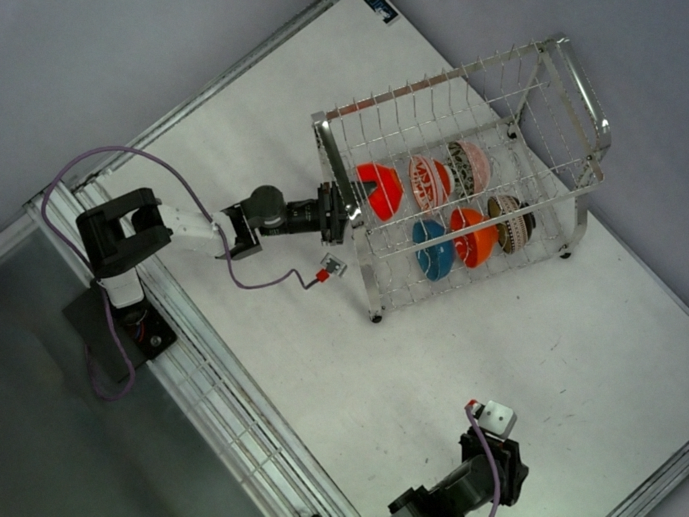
Camera-to-silver dish rack located at (332,165) range (feet)? A rough figure will do.
=> 4 feet
Camera-to-point (432,391) range (feet)? A rough figure will do.
=> 5 feet
Camera-to-point (20,144) range (feet)? A rough figure will do.
=> 5 feet
Camera-to-point (142,325) range (feet)? A rough figure will do.
=> 5 feet
Camera-to-point (348,396) range (feet)? A rough figure will do.
=> 5 feet
